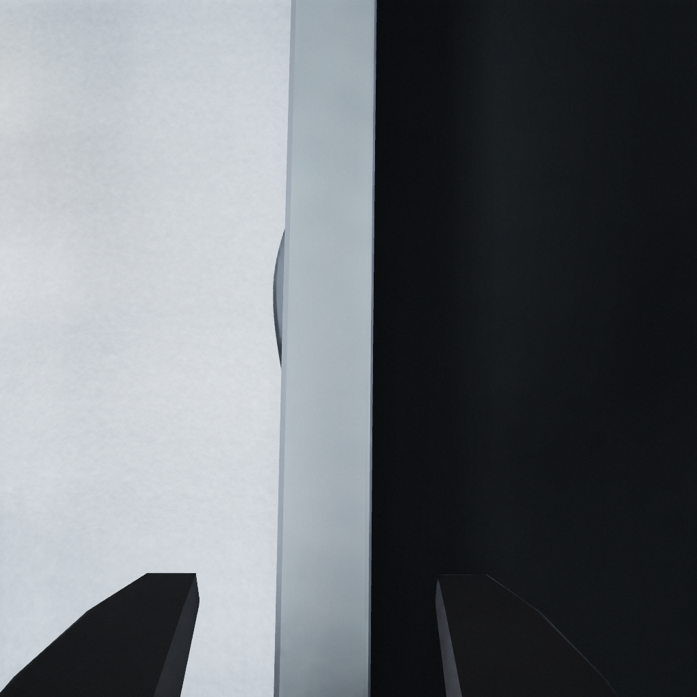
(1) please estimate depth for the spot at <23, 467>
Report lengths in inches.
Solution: Estimated at 8.6in.
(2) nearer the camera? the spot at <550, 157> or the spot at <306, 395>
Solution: The spot at <306, 395>, by the look of it.
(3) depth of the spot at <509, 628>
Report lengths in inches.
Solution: Roughly 4.3in.
